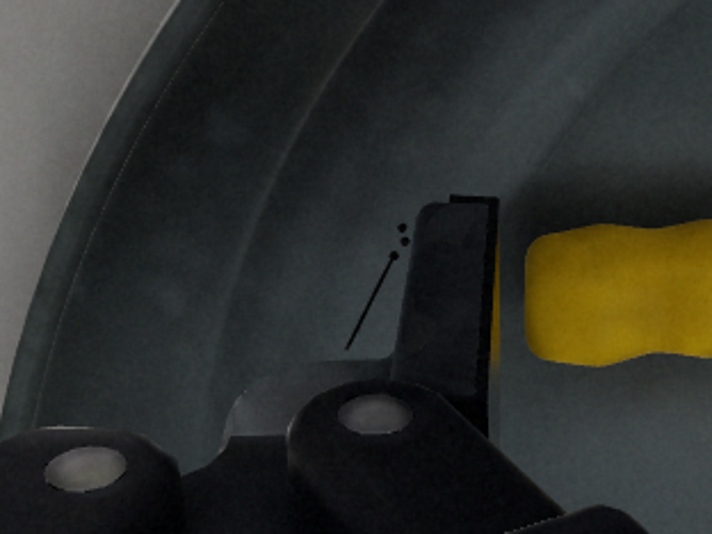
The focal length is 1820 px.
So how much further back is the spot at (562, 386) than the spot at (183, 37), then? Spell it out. five centimetres
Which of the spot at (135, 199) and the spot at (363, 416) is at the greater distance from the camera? the spot at (135, 199)
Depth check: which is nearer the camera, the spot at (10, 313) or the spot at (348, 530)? the spot at (348, 530)
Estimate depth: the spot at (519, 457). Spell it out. twenty centimetres
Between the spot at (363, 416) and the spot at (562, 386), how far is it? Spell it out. eight centimetres
